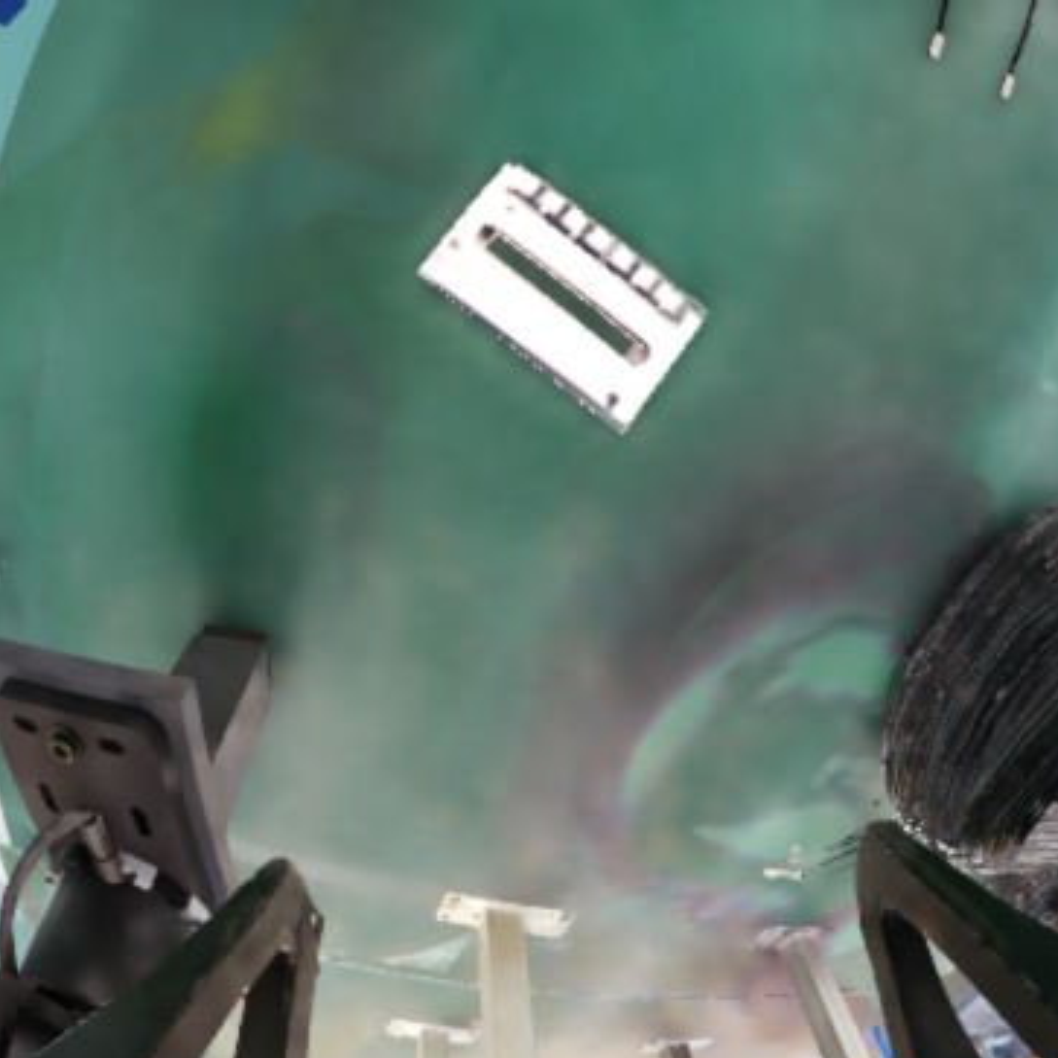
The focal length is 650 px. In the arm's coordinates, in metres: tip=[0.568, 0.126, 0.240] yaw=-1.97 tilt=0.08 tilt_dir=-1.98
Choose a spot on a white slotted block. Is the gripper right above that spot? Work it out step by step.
White slotted block: at (566, 257)
Going straight down, the gripper lands at: (516, 439)
Gap right in the picture ≈ 0.027 m
Gap up in the picture ≈ 0.086 m
Picture right, in the arm's axes = (cos(yaw), sin(yaw)) = (cos(-1.97), sin(-1.97)) = (-0.389, -0.921)
Picture up, in the arm's axes = (-sin(yaw), cos(yaw)) = (0.921, -0.389)
Move = gap right · picture right + gap up · picture up = 0.027 · (-0.389, -0.921) + 0.086 · (0.921, -0.389) = (0.069, -0.058) m
Goal = tip + move = (0.568, 0.126) + (0.069, -0.058) = (0.637, 0.068) m
Length of the move = √(0.069² + (-0.058)²) = 0.090 m
Lined up (within 0.02 m)? 0.090 ≥ 0.02, so no
